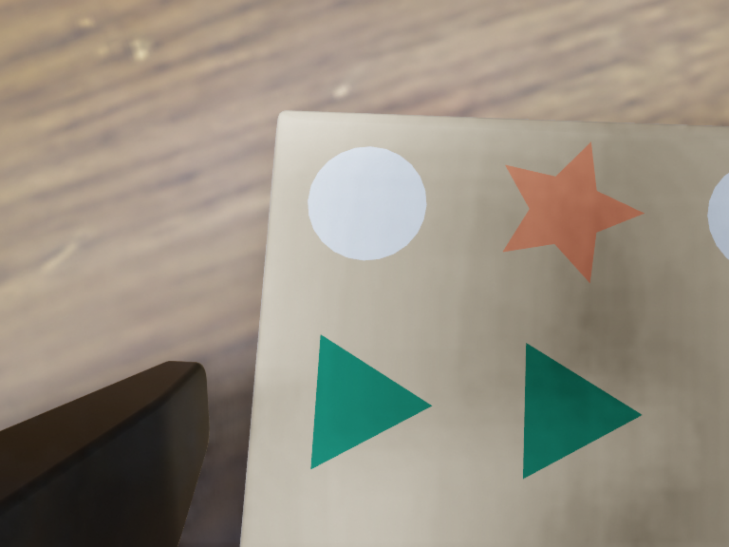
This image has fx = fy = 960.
- side shift to align with the surface at (271, 61) (centimetres; use signs: + is left): 4.2
- gripper move to the surface at (422, 55) (L/R, U/D, F/B) (centimetres; use signs: + is left and up and forward): [1.8, 3.3, 6.1]
- the surface at (673, 97) fingertip range (centimetres): 6.8
